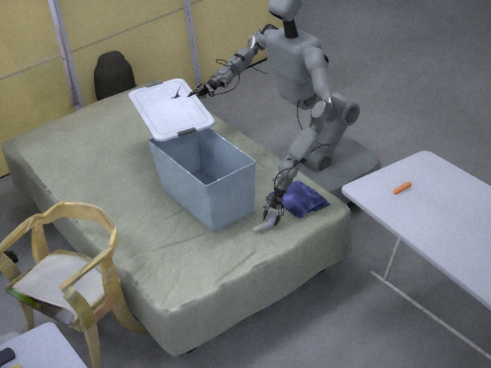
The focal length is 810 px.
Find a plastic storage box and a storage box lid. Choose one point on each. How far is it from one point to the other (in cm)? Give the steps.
Plastic storage box: at (222, 181), depth ≈ 412.4 cm
Storage box lid: at (161, 119), depth ≈ 450.3 cm
Offset in the image plane ≈ 49.4 cm
Depth offset = 450.3 - 412.4 = 37.9 cm
Distance = sqrt(offset in the image plane^2 + depth offset^2) = sqrt(49.4^2 + 37.9^2) = 62.3 cm
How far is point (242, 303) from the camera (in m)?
4.108
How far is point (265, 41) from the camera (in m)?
4.608
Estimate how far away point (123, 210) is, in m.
4.510
